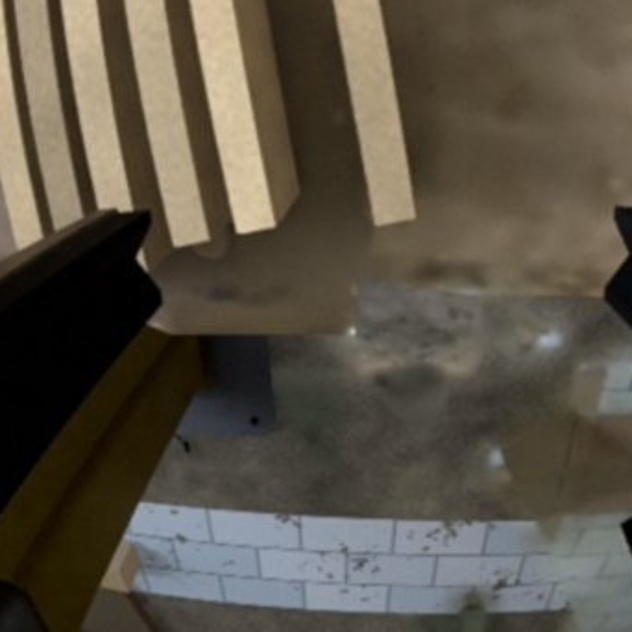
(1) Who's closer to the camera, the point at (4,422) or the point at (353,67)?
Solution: point at (4,422)
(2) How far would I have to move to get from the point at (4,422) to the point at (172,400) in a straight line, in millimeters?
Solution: 999
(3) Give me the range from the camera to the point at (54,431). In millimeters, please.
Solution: 73
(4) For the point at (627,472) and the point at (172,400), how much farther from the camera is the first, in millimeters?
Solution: 215
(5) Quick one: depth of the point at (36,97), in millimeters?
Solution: 176
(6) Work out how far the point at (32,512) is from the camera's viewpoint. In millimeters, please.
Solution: 620
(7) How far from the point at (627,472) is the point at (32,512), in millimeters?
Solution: 1286
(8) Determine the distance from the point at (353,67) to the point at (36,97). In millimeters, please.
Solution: 109
